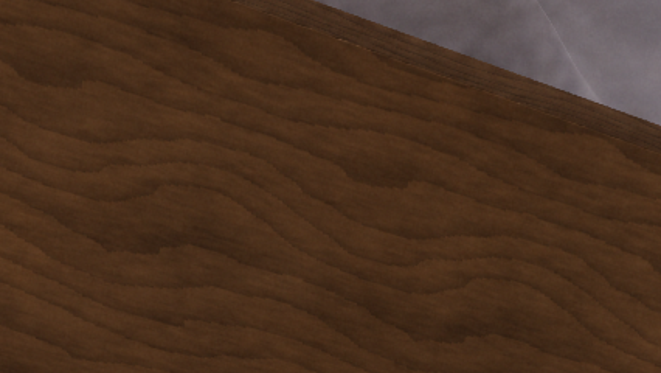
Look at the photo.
Query: How much distance separates the camera from the surface at (337, 22), in cm? Roughly is fine. Answer in JSON.
Result: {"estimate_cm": 23}
Query: For this image, is the surface at (249, 167) less than 52 cm away from the camera? Answer in JSON.
Result: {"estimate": true}
Query: What's the depth of the surface at (45, 202) in this frame, in cm? Roughly is fine. Answer in JSON.
Result: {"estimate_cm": 23}
Query: Report the point-to-point distance between the surface at (402, 36) and the surface at (45, 202). [cm] Roughly is fine. Answer in JSON.
Result: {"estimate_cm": 8}
Query: What is the distance between the surface at (337, 22) and the surface at (249, 167), measured point to point, in cm? Roughly is fine. Answer in JSON.
Result: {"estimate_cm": 3}
Query: From where this photo was taken, how far away is the surface at (605, 347), in cm? Roughly is fine. Answer in JSON.
Result: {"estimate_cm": 24}
Query: Length of the straight line joining the surface at (134, 216) and the surface at (0, 261), in cm? Roughly is fine. Answer in JSON.
Result: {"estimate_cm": 3}
